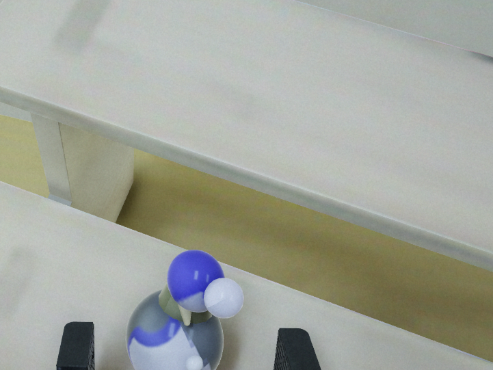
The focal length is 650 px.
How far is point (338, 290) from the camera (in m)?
0.331
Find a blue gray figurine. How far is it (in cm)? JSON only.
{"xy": [178, 347], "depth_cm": 16.5}
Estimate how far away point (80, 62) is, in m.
0.187
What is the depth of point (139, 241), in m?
0.222
